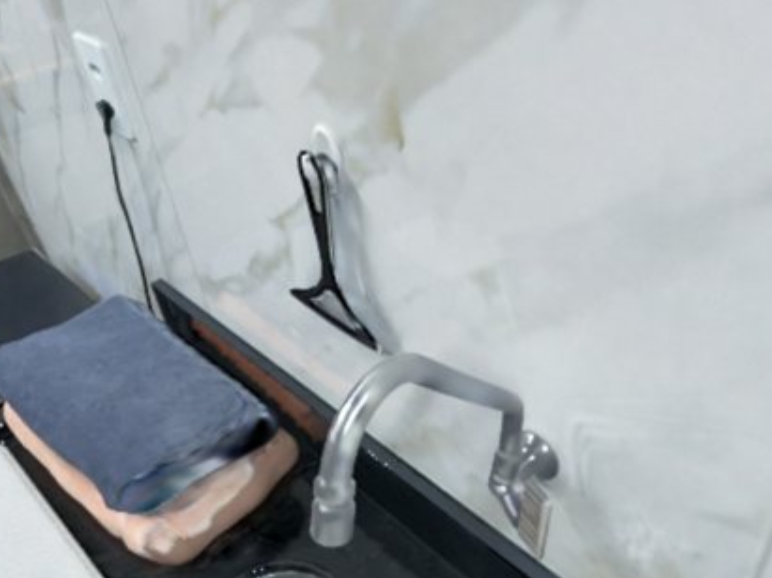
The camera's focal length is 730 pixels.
**Question:** Do you know how wide the grey blue folded towel located at column 100, row 417 is?
**Answer:** Approx. 22.4 cm

**Question:** How distant is the chrome tap located at column 421, row 370 from the grey blue folded towel located at column 100, row 417?
**Answer:** Approx. 59.0 cm

**Question:** What's the distance from my viewpoint to the chrome tap located at column 421, row 370?
**Answer:** Approx. 39.7 cm

**Question:** please estimate depth for the grey blue folded towel located at column 100, row 417
**Answer:** Approx. 84.6 cm

